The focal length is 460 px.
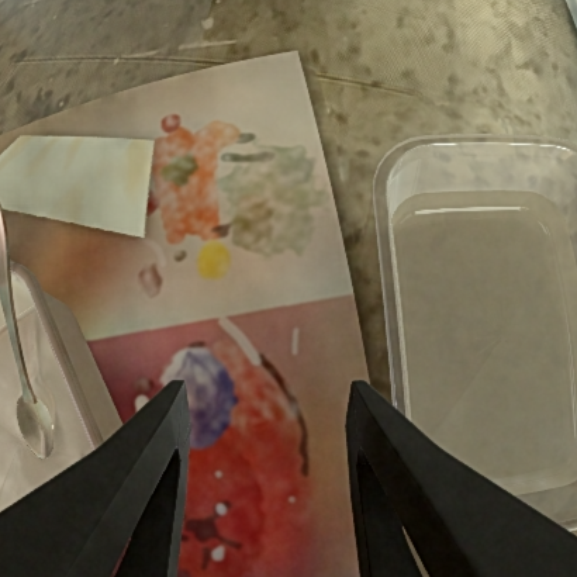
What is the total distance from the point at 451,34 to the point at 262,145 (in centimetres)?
14.3

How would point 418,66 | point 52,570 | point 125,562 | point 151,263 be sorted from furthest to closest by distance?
point 418,66 → point 151,263 → point 125,562 → point 52,570

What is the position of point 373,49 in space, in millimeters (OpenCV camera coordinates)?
(51, -142, 249)

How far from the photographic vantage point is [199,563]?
0.600 ft

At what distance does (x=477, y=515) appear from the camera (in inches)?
1.84

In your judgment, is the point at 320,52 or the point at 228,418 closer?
the point at 228,418

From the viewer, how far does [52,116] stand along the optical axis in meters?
0.257

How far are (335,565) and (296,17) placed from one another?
30.5 cm

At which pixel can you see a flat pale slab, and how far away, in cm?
(93, 193), 23.4 cm

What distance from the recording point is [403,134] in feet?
0.759

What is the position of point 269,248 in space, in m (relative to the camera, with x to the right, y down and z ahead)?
(-0.009, -0.019, 0.218)

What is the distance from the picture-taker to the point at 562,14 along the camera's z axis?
0.250 metres

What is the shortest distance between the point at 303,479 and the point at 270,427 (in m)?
0.027

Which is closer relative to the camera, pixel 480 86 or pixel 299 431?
pixel 299 431

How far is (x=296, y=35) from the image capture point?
0.256m

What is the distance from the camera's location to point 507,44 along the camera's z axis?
0.244m

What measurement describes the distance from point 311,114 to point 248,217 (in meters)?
0.068

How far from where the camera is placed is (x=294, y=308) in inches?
8.21
